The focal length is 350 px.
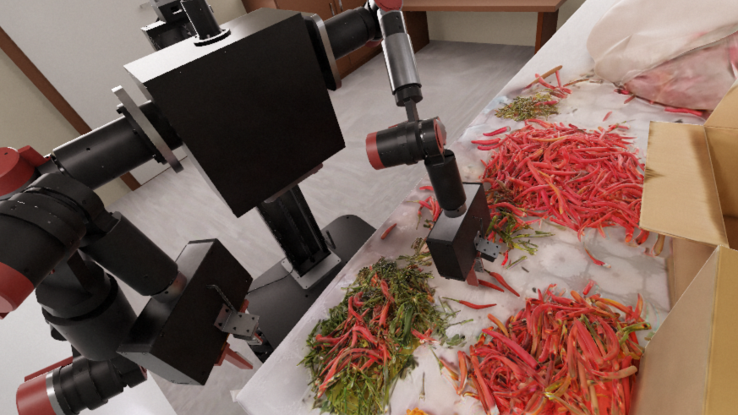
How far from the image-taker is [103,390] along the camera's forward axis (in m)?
0.445

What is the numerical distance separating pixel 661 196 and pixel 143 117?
30.57 inches

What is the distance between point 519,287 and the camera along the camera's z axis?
63.4cm

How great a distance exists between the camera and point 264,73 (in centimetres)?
64.6

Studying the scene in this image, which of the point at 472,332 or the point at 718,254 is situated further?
the point at 472,332

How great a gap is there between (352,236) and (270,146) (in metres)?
0.759

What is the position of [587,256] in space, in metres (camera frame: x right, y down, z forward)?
(0.407, 0.091, 0.645)

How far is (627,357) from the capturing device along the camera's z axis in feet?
1.503

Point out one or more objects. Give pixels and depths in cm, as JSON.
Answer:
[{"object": "whitish sack", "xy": [655, 19], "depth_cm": 91.9}]

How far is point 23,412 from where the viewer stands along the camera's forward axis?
0.408 m

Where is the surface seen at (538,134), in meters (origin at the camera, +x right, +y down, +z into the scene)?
(0.428, -0.184, 0.876)

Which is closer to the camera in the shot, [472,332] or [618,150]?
[472,332]

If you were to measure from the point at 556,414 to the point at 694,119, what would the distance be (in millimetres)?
818

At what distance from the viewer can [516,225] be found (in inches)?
28.11

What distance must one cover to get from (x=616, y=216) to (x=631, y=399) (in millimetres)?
356

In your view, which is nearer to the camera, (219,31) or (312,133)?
(219,31)

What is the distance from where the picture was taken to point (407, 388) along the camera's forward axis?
1.838 ft

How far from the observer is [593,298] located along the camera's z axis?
577 millimetres
